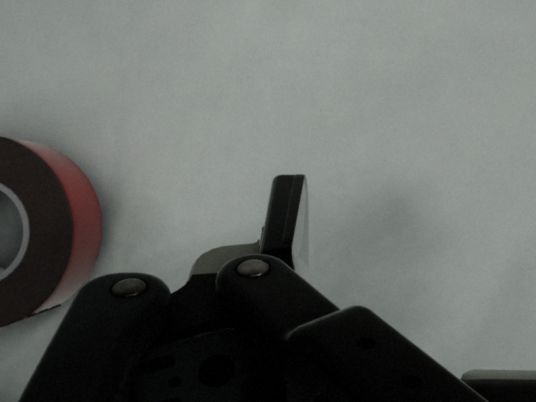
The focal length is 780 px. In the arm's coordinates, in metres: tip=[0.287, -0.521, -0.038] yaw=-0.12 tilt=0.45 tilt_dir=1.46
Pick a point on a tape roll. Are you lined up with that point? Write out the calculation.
Tape roll: at (51, 228)
Spot straight below the gripper: (450, 200)
Gap right in the picture ≈ -0.109 m
Gap up in the picture ≈ -0.007 m
Picture right, in the arm's axes = (cos(yaw), sin(yaw)) = (cos(-0.12), sin(-0.12)) = (0.993, -0.120)
Picture up, in the arm's axes = (-sin(yaw), cos(yaw)) = (0.120, 0.993)
Move = gap right · picture right + gap up · picture up = -0.109 · (0.993, -0.120) + (-0.007) · (0.120, 0.993) = (-0.109, 0.006) m
Target = tip + move = (0.287, -0.521) + (-0.109, 0.006) = (0.178, -0.515) m
Length of the move = √((-0.109)² + 0.006²) = 0.109 m
Lined up (within 0.02 m)? 0.109 ≥ 0.02, so no
